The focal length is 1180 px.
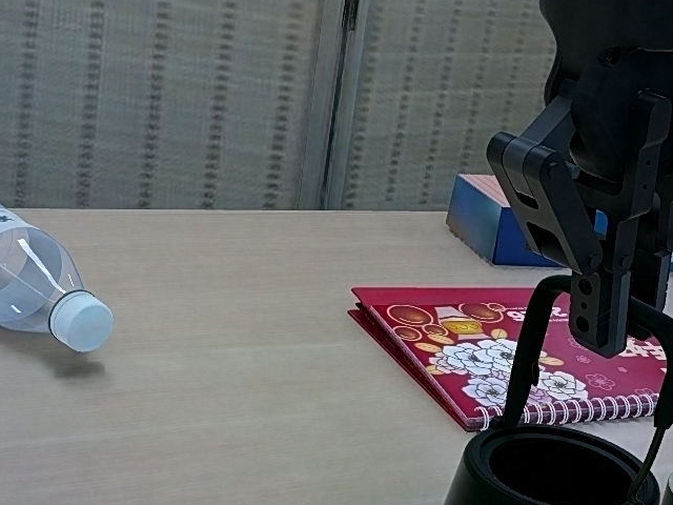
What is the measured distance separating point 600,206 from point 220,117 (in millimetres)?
834

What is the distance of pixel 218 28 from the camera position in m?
1.185

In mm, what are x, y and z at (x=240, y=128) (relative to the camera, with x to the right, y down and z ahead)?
(-98, -126, 1216)

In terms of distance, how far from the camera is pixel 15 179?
1.241 m

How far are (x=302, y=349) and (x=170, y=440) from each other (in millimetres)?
153

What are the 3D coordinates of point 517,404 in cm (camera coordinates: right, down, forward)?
(7.5, 6.3, 48.5)

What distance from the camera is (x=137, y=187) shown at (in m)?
1.239

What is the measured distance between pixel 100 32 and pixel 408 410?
0.650 meters

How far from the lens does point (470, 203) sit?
1009 mm

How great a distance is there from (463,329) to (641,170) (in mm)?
388

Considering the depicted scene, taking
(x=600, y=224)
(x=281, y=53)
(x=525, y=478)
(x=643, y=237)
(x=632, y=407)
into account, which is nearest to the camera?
(x=643, y=237)

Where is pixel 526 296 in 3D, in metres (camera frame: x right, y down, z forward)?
(0.140, 0.032, 0.864)

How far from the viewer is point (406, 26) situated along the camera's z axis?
1.244m

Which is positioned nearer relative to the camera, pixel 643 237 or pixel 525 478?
pixel 643 237

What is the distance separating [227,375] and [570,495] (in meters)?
0.252

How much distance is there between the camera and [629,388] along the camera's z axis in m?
0.747

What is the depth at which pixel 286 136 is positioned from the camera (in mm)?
1216

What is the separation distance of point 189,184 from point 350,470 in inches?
26.27

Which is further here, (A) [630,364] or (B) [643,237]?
(A) [630,364]

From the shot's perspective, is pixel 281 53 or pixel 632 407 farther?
pixel 281 53

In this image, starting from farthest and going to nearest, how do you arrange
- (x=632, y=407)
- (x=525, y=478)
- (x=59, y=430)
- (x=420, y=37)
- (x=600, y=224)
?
(x=420, y=37), (x=600, y=224), (x=632, y=407), (x=59, y=430), (x=525, y=478)

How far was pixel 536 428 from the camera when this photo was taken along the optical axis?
0.499m

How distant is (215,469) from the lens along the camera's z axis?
0.596 m
